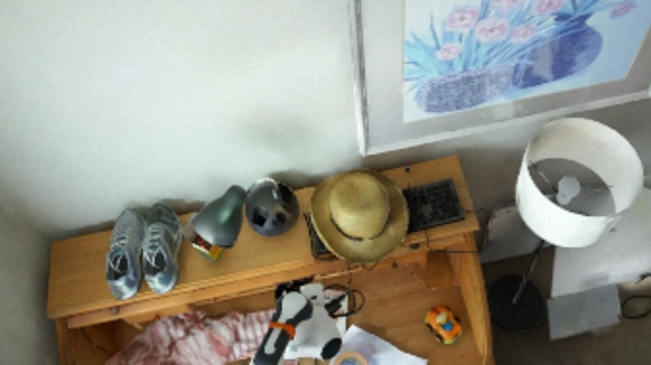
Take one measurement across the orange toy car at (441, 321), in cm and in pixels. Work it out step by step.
True size ≈ 12.4 cm
Edge pixels: (429, 309), (457, 337)
Size in pixels = √((457 − 429)² + (337 − 309)²) = 40 px
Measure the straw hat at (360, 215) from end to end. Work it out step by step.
True size ≈ 28.8 cm
Edge pixels: (343, 172), (378, 260)
Size in pixels = √((378 − 343)² + (260 − 172)²) = 95 px
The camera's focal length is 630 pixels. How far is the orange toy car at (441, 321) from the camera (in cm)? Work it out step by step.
Depth = focal length × true size ÷ size in pixels = 630 × 12.4 ÷ 40 = 195.3 cm
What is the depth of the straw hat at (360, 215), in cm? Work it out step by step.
Depth = focal length × true size ÷ size in pixels = 630 × 28.8 ÷ 95 = 191.0 cm
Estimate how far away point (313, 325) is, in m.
1.72
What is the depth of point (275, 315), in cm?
162.6
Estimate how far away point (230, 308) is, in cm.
219.3
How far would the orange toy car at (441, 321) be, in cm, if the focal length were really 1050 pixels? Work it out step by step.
Depth = focal length × true size ÷ size in pixels = 1050 × 12.4 ÷ 40 = 325.5 cm
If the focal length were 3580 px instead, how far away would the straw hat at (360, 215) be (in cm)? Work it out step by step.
Depth = focal length × true size ÷ size in pixels = 3580 × 28.8 ÷ 95 = 1085.3 cm
